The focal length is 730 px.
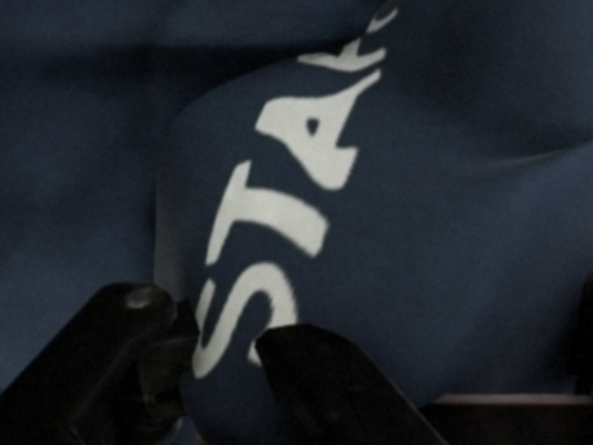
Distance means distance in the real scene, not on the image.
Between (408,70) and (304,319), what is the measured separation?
0.203 ft

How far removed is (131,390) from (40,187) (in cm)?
8.5

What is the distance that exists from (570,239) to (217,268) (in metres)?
0.06

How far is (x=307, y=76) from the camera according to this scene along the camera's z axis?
16.0 centimetres

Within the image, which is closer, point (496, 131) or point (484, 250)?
point (484, 250)

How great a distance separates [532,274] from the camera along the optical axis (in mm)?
112

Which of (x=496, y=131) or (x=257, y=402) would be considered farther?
(x=496, y=131)

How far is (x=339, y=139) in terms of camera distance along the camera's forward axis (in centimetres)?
13.5

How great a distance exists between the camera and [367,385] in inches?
3.42

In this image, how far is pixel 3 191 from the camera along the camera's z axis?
186 mm

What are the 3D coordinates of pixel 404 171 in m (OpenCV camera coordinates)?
(0.018, -0.008, 0.122)

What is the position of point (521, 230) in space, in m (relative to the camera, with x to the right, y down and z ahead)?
(0.033, 0.001, 0.108)

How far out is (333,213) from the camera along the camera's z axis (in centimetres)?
11.6

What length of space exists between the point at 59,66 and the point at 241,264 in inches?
3.20

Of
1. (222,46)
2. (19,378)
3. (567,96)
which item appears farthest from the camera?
(222,46)

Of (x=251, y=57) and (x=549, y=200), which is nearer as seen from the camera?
(x=549, y=200)

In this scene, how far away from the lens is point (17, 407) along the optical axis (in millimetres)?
88

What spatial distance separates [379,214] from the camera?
111mm

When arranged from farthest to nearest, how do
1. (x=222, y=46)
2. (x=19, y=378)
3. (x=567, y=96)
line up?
(x=222, y=46)
(x=567, y=96)
(x=19, y=378)

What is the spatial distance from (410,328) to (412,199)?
2.3 cm

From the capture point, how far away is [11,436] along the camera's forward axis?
3.28 inches

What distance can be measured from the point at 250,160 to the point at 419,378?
0.193 feet

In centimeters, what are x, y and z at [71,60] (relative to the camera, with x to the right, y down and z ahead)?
(-5.2, -3.8, 16.8)
